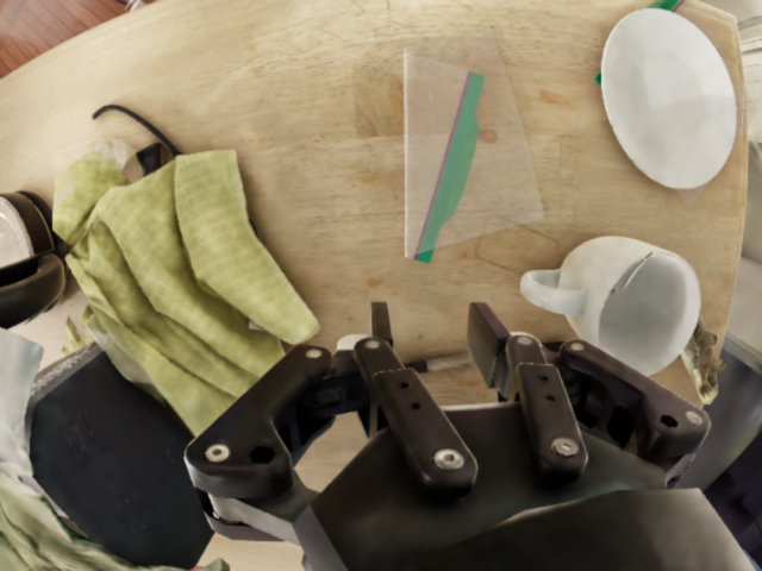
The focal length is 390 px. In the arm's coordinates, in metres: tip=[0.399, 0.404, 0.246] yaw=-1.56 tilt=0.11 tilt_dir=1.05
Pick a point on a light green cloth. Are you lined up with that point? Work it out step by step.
Light green cloth: pixel (167, 292)
Going straight down, the gripper lands at: (412, 245)
Offset right in the image ≈ -0.197 m
Offset up in the image ≈ -0.032 m
Image right, in the arm's axes = (cos(yaw), sin(yaw)) = (cos(-1.56), sin(-1.56)) = (0.011, -1.000)
Image up, in the arm's axes = (-sin(yaw), cos(yaw)) = (1.000, 0.011)
Move = offset right × image right + offset up × image up = -0.197 × (0.011, -1.000) + (-0.032) × (1.000, 0.011) = (-0.034, 0.197) m
New position = tip + move = (0.399, 0.404) + (-0.034, 0.197) = (0.365, 0.601) m
Length of the move = √((-0.034)² + 0.197²) = 0.200 m
Lined up (within 0.02 m)? 0.200 ≥ 0.02, so no
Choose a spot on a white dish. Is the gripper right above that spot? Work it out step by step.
White dish: pixel (682, 135)
Going straight down, the gripper lands at: (412, 245)
Offset right in the image ≈ 0.255 m
Offset up in the image ≈ 0.127 m
Image right, in the arm's axes = (cos(yaw), sin(yaw)) = (cos(-1.56), sin(-1.56)) = (0.011, -1.000)
Image up, in the arm's axes = (-sin(yaw), cos(yaw)) = (1.000, 0.011)
Move = offset right × image right + offset up × image up = 0.255 × (0.011, -1.000) + 0.127 × (1.000, 0.011) = (0.130, -0.254) m
New position = tip + move = (0.399, 0.404) + (0.130, -0.254) = (0.529, 0.150) m
Length of the move = √(0.130² + (-0.254)²) = 0.285 m
Lined up (within 0.02 m)? 0.285 ≥ 0.02, so no
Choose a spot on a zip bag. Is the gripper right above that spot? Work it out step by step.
Zip bag: pixel (450, 94)
Going straight down, the gripper lands at: (412, 245)
Offset right in the image ≈ 0.024 m
Offset up in the image ≈ 0.126 m
Image right, in the arm's axes = (cos(yaw), sin(yaw)) = (cos(-1.56), sin(-1.56)) = (0.011, -1.000)
Image up, in the arm's axes = (-sin(yaw), cos(yaw)) = (1.000, 0.011)
Move = offset right × image right + offset up × image up = 0.024 × (0.011, -1.000) + 0.126 × (1.000, 0.011) = (0.126, -0.023) m
New position = tip + move = (0.399, 0.404) + (0.126, -0.023) = (0.525, 0.381) m
Length of the move = √(0.126² + (-0.023)²) = 0.128 m
Lined up (within 0.02 m)? 0.128 ≥ 0.02, so no
